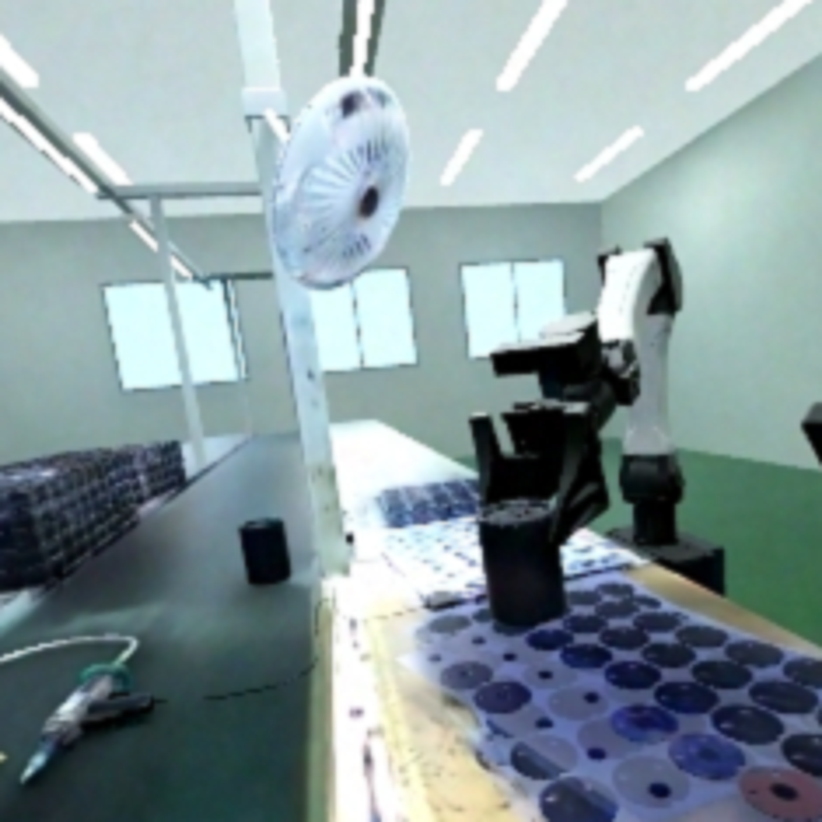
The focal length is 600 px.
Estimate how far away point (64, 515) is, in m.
1.118
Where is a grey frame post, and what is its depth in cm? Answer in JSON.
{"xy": [313, 411], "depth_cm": 83.4}
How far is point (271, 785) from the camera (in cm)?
47.3
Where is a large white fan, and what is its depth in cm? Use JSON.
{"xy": [327, 152], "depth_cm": 49.6}
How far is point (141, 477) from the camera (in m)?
1.739
